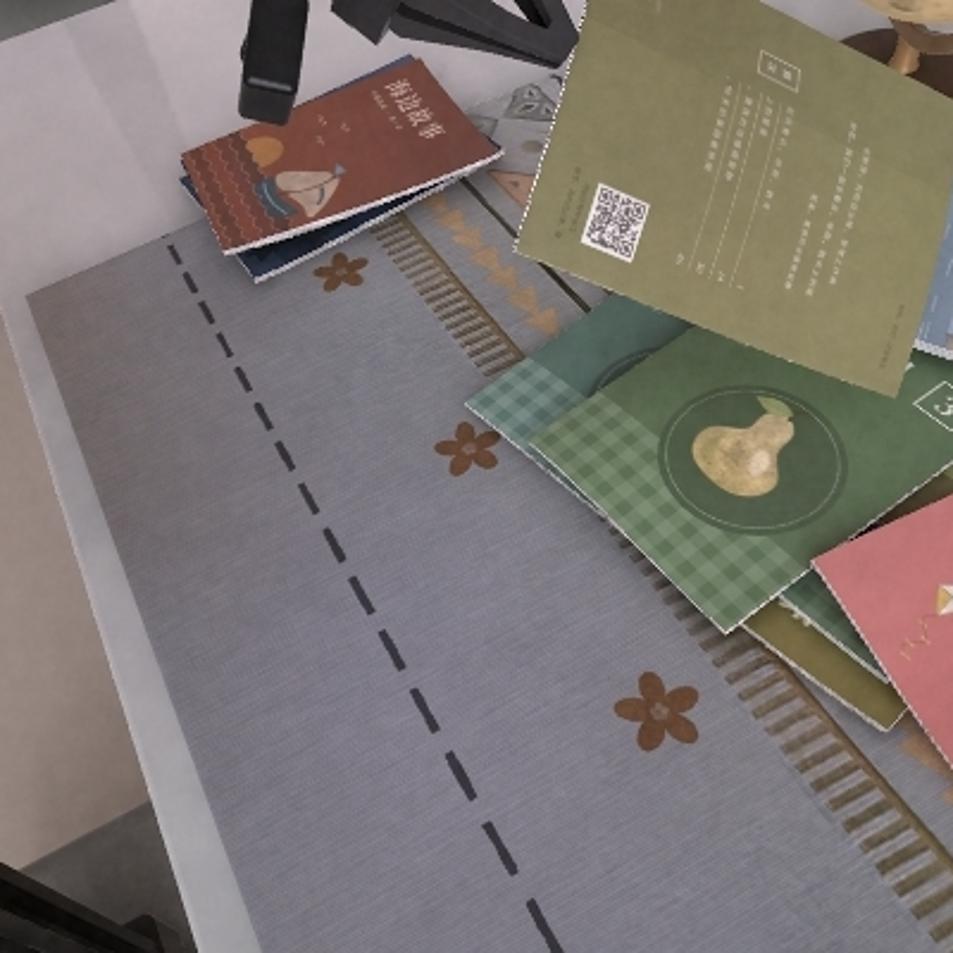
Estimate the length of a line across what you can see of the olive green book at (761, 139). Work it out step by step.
Actual span ~ 16.5 cm
Endpoints: (696, 323), (803, 24)
Apparent span = sqrt((803 - 696)**2 + (323 - 24)**2) = 318 px
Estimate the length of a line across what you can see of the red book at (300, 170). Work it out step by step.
Actual span ~ 22.5 cm
Endpoints: (205, 209), (459, 107)
Apparent span = sqrt((459 - 205)**2 + (209 - 107)**2) = 274 px
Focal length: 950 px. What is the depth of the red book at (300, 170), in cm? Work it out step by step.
Depth = focal length * actual span / apparent span = 950 * 22.5 / 274 = 78.0 cm
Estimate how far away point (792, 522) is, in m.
0.51
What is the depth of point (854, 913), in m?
0.42
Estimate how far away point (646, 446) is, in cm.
55.5
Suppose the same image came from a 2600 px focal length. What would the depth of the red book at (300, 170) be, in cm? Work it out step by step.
Depth = focal length * actual span / apparent span = 2600 * 22.5 / 274 = 213.5 cm
